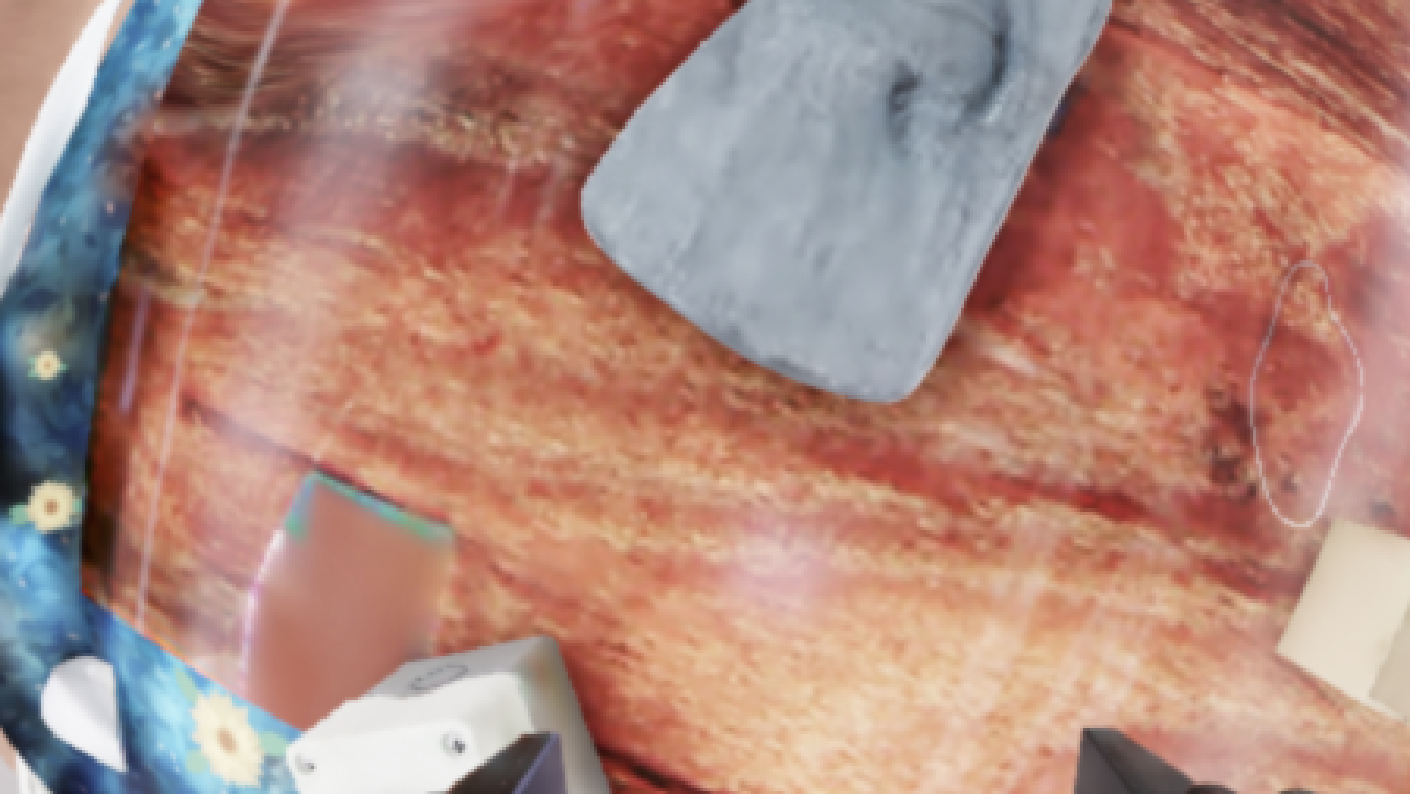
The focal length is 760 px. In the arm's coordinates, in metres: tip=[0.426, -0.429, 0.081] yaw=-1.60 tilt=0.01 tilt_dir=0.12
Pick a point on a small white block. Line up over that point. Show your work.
Small white block: at (89, 720)
Where the gripper would land: (813, 596)
Offset right in the image ≈ -0.367 m
Offset up in the image ≈ -0.079 m
Image right, in the arm's axes = (cos(yaw), sin(yaw)) = (cos(-1.60), sin(-1.60)) = (-0.029, -1.000)
Image up, in the arm's axes = (-sin(yaw), cos(yaw)) = (1.000, -0.029)
Move = offset right × image right + offset up × image up = -0.367 × (-0.029, -1.000) + (-0.079) × (1.000, -0.029) = (-0.068, 0.369) m
Goal = tip + move = (0.426, -0.429) + (-0.068, 0.369) = (0.358, -0.060) m
Length of the move = √((-0.068)² + 0.369²) = 0.375 m
Lined up before moving (within 0.02 m)? 0.375 ≥ 0.02, so no
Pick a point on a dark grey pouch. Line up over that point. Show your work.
Dark grey pouch: at (836, 262)
Where the gripper would land: (813, 596)
Offset right in the image ≈ 0.007 m
Offset up in the image ≈ 0.110 m
Image right, in the arm's axes = (cos(yaw), sin(yaw)) = (cos(-1.60), sin(-1.60)) = (-0.029, -1.000)
Image up, in the arm's axes = (-sin(yaw), cos(yaw)) = (1.000, -0.029)
Move = offset right × image right + offset up × image up = 0.007 × (-0.029, -1.000) + 0.110 × (1.000, -0.029) = (0.110, -0.010) m
Goal = tip + move = (0.426, -0.429) + (0.110, -0.010) = (0.536, -0.439) m
Length of the move = √(0.110² + (-0.010)²) = 0.110 m
Lined up before moving (within 0.02 m)? 0.110 ≥ 0.02, so no
